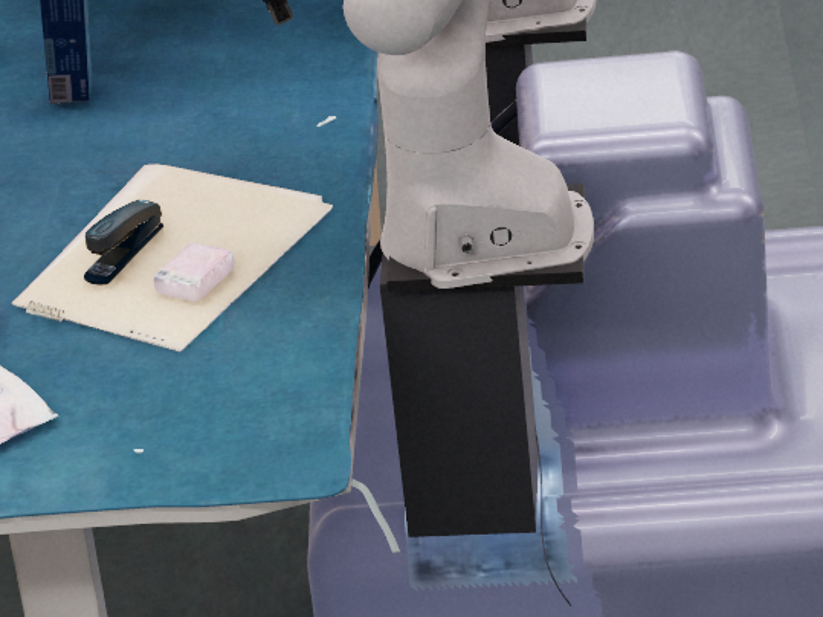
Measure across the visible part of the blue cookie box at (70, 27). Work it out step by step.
True span ~ 5.3 cm
Opposite edges: (42, 31), (88, 26)
Apparent span = sqrt((88 - 42)**2 + (31 - 26)**2) = 46 px
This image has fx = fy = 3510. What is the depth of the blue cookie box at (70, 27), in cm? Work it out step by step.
Depth = focal length * true span / apparent span = 3510 * 5.3 / 46 = 404.4 cm
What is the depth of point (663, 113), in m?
3.817
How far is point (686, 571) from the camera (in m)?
3.838
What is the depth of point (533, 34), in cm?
403.3
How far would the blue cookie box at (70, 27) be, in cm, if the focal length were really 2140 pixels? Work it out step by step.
Depth = focal length * true span / apparent span = 2140 * 5.3 / 46 = 246.6 cm
